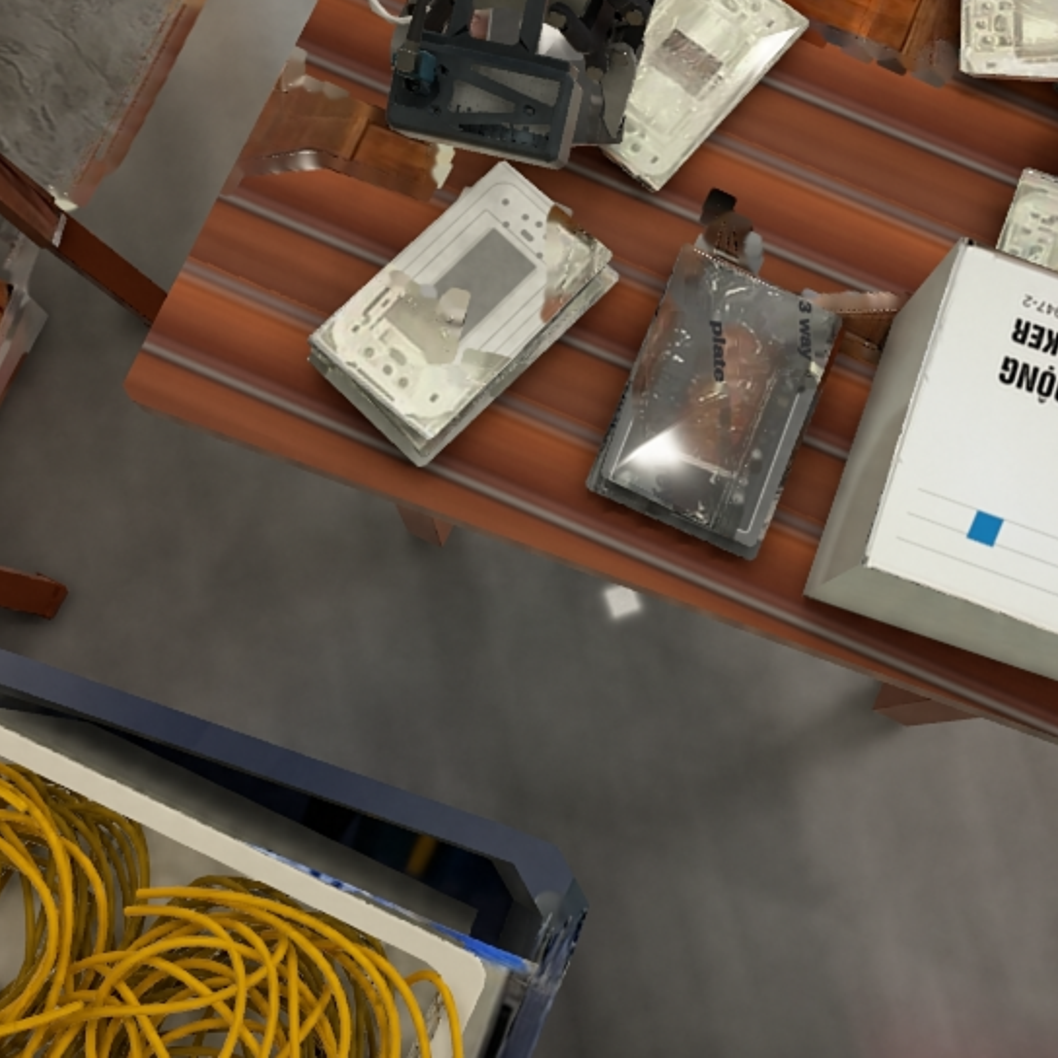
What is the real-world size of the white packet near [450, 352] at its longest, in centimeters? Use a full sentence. Tip to tip, the white packet near [450, 352] measures about 12.6 centimetres.
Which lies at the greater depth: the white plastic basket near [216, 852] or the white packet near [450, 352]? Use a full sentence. Between the white plastic basket near [216, 852] and the white packet near [450, 352], the greater distance from the camera belongs to the white plastic basket.
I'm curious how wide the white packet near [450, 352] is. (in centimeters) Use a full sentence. The white packet near [450, 352] measures 7.2 centimetres across.
